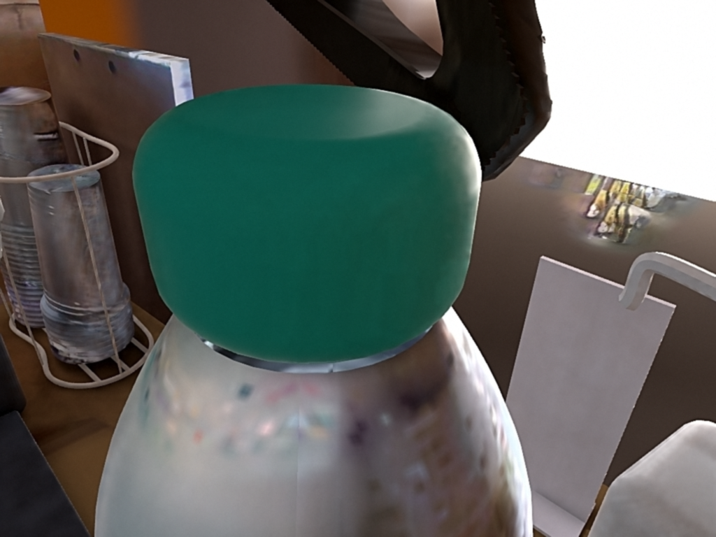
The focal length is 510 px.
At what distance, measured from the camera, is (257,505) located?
3.8 centimetres

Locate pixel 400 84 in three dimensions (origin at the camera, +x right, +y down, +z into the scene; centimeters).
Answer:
(0.6, -2.5, 6.9)

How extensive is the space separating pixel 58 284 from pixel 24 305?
9.7 cm

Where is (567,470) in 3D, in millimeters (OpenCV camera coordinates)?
(122, 118, 299)

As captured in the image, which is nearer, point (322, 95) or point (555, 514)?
point (322, 95)

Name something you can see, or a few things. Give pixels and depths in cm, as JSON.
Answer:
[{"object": "white wire cup holder", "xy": [114, 149], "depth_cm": 36.8}]

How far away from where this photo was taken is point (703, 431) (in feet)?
0.57

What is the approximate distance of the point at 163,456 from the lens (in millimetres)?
42

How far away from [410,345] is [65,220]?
1.136 ft

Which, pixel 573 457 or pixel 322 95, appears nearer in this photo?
pixel 322 95

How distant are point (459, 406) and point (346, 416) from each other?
1.1 cm

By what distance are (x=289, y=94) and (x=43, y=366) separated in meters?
0.45

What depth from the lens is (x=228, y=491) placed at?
0.04m

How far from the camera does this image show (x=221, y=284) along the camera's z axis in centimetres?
3.3

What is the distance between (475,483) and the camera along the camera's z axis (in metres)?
0.04

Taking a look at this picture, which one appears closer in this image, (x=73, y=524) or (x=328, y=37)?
(x=328, y=37)

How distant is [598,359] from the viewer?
0.26 metres

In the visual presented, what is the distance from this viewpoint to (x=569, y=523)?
30.4 cm
